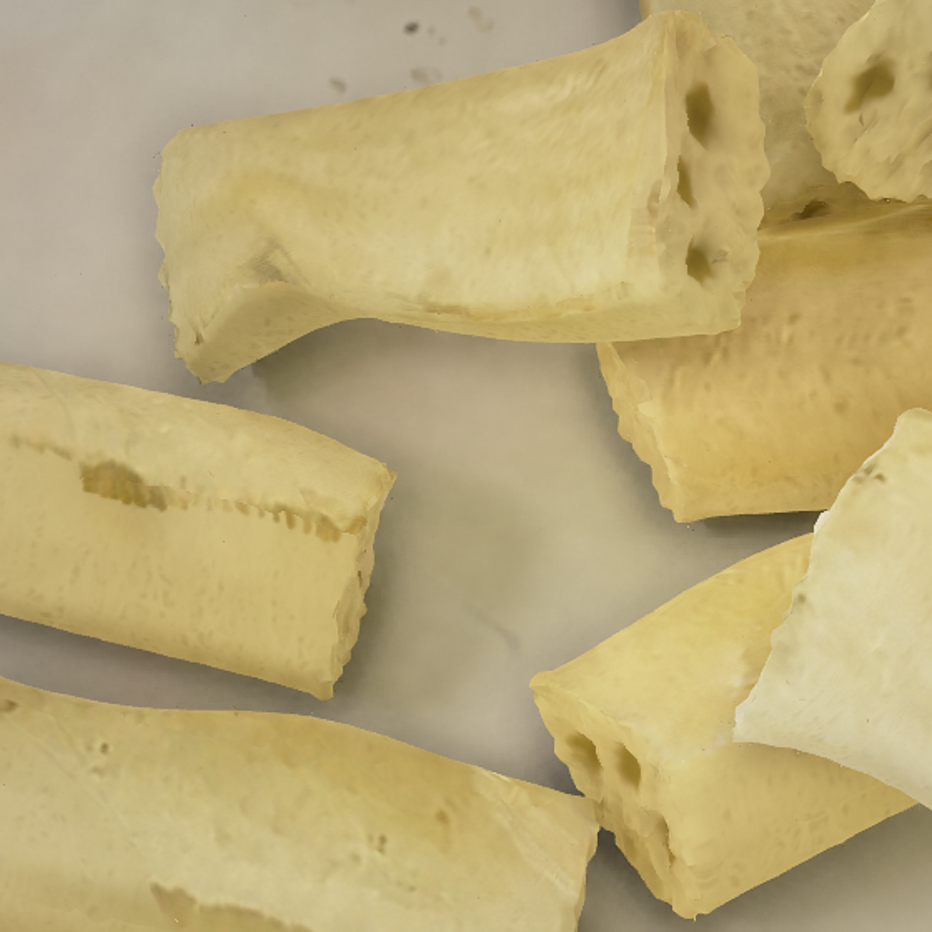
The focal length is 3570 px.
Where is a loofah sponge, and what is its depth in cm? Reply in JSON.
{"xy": [589, 217], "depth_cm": 74.1}
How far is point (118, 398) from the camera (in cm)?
78.0
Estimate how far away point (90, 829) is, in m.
0.73
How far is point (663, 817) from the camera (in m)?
0.76
